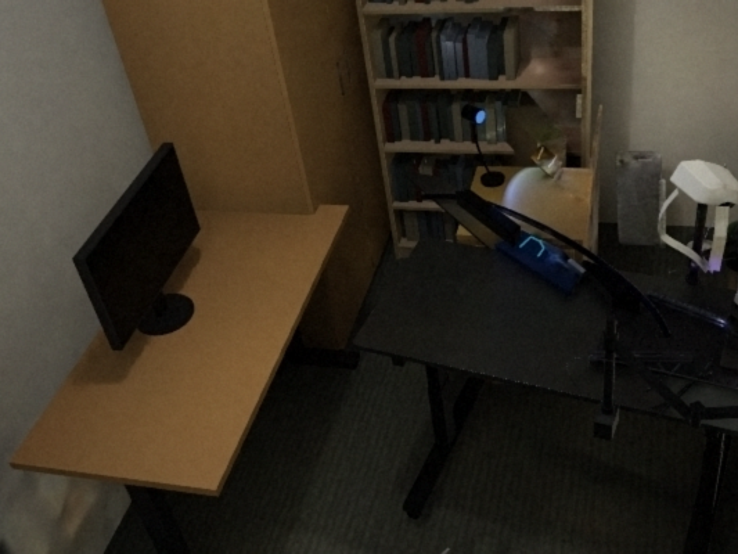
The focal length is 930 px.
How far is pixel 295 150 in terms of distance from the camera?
3.240m

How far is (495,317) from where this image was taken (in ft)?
9.219

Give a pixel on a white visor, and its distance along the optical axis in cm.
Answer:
(722, 191), 251.0 cm

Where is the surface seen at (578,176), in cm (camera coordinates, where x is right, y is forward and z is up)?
(75.6, 334.5, 36.3)

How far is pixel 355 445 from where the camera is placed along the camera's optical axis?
3.490m

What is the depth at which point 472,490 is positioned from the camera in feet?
10.668

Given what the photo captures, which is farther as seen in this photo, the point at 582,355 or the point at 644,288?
the point at 644,288

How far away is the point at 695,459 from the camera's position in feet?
10.559

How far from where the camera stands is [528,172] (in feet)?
11.195

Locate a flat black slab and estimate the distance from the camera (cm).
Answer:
(604,277), 280.4 cm

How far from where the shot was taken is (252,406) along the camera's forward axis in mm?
2704

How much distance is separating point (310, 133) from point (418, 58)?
0.649 m

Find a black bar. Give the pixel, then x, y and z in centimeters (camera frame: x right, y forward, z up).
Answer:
(472, 202), at (35.6, 318.2, 25.4)

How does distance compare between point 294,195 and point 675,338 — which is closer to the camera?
point 675,338

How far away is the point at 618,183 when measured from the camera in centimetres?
400.3

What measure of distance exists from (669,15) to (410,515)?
2.152m

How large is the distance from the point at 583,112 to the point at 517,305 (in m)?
1.106

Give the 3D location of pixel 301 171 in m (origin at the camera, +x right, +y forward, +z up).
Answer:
(-0.240, 3.293, 0.375)

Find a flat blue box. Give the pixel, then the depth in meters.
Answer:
(560,272), 2.891 meters

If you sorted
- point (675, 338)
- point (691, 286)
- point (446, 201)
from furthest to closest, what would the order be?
point (446, 201) > point (691, 286) > point (675, 338)

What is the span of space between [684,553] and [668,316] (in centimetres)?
75.8
